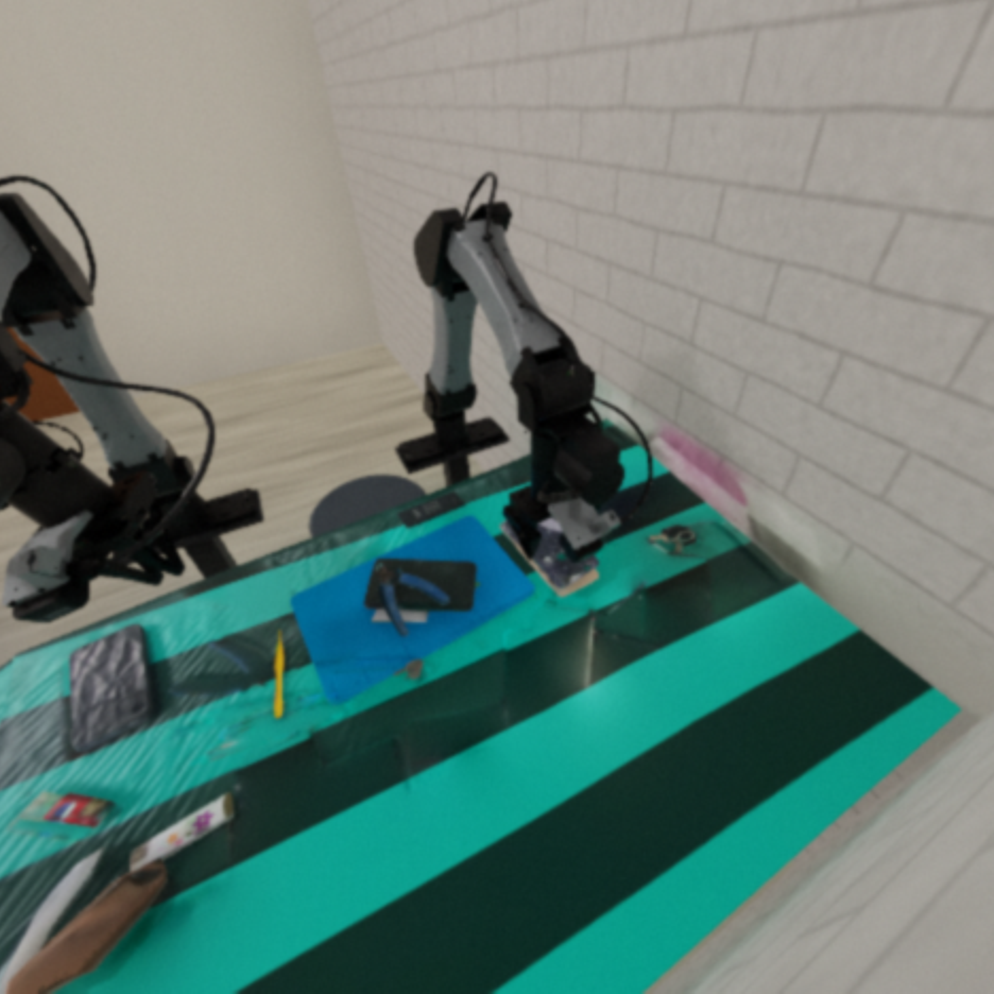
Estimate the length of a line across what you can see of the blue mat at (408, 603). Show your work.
Real size ≈ 28.9 cm
Opposite edges: (310, 653), (507, 554)
Apparent size = √((507 − 310)² + (653 − 554)²) = 220 px
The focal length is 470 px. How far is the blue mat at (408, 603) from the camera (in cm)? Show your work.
Depth = focal length × real size / apparent size = 470 × 28.9 / 220 = 61.7 cm
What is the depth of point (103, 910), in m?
0.39
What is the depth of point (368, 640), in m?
0.60
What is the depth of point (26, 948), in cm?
38.5
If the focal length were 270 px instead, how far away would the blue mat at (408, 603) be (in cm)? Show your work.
Depth = focal length × real size / apparent size = 270 × 28.9 / 220 = 35.5 cm
